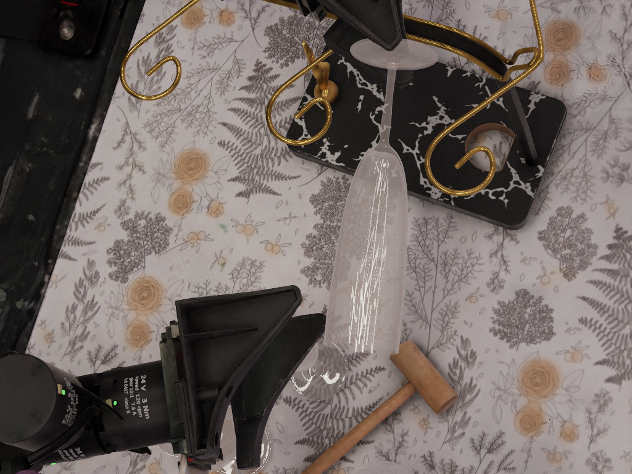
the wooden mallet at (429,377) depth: 1.17 metres
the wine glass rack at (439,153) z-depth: 1.24 metres
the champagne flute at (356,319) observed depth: 0.81 metres
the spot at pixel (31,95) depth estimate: 1.37 metres
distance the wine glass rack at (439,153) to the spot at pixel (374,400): 0.26 metres
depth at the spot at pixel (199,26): 1.35 metres
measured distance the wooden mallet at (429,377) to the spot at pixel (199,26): 0.48 metres
